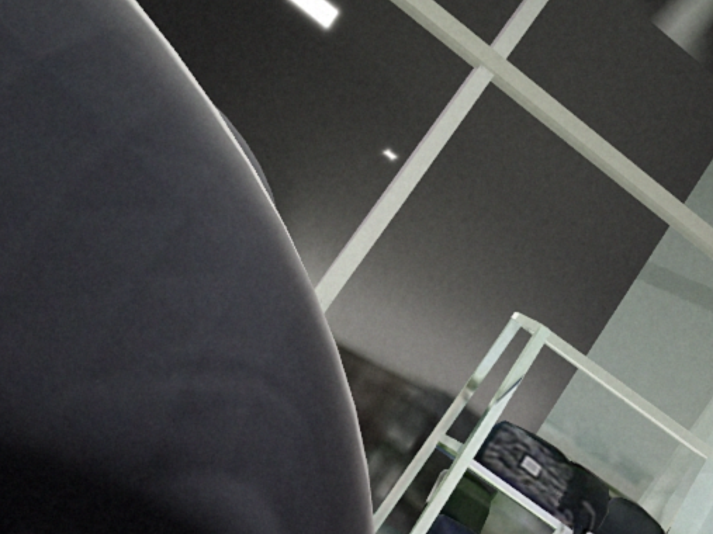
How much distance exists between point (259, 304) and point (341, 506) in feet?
0.077

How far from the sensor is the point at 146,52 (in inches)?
3.20

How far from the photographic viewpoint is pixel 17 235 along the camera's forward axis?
5.6 centimetres

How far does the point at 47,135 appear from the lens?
0.062 m

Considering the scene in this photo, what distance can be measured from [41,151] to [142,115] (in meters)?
0.014

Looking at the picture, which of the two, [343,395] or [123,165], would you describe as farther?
[343,395]

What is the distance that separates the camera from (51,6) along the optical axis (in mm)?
70

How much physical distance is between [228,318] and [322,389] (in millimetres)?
17

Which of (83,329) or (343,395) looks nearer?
(83,329)

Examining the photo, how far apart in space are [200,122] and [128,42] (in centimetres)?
1.1

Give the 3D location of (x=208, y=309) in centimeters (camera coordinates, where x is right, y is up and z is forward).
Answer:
(-1.3, -0.4, 7.1)

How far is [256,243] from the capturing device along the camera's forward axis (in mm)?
82

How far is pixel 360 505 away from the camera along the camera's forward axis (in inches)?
3.51

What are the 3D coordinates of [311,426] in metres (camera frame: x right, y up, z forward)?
(-0.005, -0.016, 0.081)

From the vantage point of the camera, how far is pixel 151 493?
6.0cm

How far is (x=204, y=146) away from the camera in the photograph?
0.080 metres

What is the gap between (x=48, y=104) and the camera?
0.063m

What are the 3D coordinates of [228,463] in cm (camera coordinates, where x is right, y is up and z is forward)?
(-1.1, -1.7, 6.8)

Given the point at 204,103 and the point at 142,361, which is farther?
the point at 204,103

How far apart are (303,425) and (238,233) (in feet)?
0.065
